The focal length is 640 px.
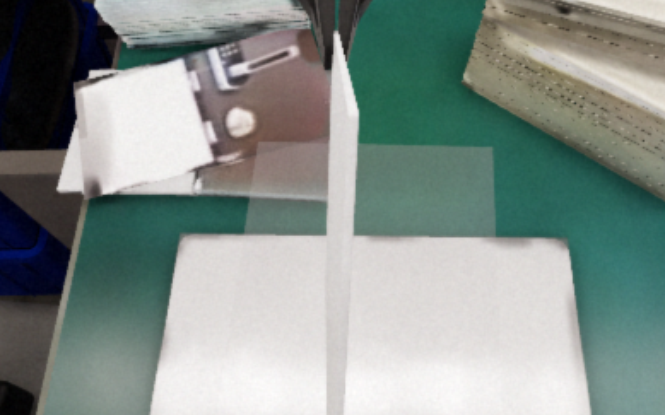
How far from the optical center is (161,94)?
0.502 metres

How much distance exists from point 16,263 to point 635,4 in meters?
1.068

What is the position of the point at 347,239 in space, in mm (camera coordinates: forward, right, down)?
(120, 3, 6)

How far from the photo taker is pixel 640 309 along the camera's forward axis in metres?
0.405

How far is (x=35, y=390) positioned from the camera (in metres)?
0.967

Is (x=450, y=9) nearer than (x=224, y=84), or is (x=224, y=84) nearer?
(x=224, y=84)

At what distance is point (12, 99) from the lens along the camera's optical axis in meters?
1.004

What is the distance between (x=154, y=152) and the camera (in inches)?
18.69

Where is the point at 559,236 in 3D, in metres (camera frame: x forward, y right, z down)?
(0.433, 0.150, 0.020)

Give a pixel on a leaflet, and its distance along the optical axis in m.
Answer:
(211, 96), 0.498 m

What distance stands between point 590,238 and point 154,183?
30.4 cm

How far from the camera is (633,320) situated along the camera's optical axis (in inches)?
15.81

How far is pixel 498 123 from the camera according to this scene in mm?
481

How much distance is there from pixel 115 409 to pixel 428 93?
318 mm

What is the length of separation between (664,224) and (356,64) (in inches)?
9.86

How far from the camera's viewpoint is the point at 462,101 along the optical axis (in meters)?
0.493

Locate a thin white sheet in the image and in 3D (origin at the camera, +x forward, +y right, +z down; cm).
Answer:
(349, 140), at (11.3, 0.3, -1.1)

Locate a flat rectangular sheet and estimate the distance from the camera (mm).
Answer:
[541, 311], 394 mm
